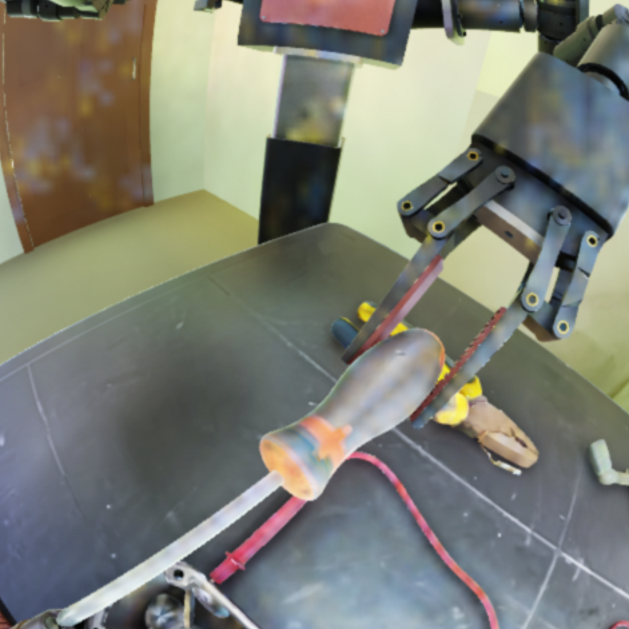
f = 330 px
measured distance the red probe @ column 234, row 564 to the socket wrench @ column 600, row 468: 26.6 centimeters
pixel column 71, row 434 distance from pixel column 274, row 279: 21.6 centimeters
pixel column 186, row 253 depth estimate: 163.1 centimeters
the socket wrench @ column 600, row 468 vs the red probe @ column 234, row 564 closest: the red probe
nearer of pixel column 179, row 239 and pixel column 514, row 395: pixel column 514, row 395
